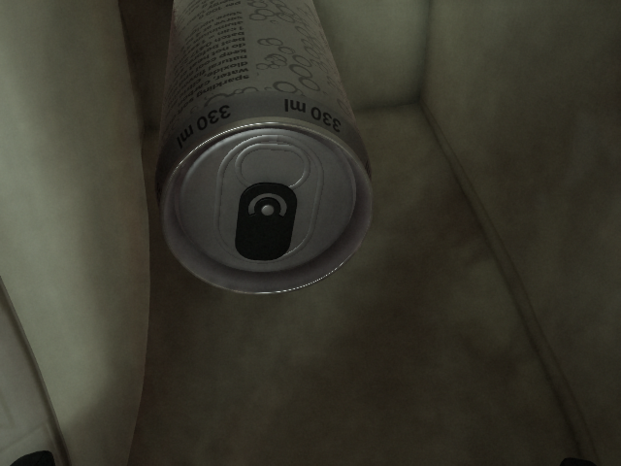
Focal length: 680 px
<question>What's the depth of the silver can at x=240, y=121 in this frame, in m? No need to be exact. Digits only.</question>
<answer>0.15</answer>
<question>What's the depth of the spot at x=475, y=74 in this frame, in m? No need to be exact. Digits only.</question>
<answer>0.27</answer>
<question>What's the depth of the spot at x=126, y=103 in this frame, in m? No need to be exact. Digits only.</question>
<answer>0.12</answer>
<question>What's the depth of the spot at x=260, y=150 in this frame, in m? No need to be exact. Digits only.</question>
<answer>0.16</answer>
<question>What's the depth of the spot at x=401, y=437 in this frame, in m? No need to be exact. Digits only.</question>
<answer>0.19</answer>
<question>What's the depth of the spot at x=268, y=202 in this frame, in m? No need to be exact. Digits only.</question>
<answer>0.17</answer>
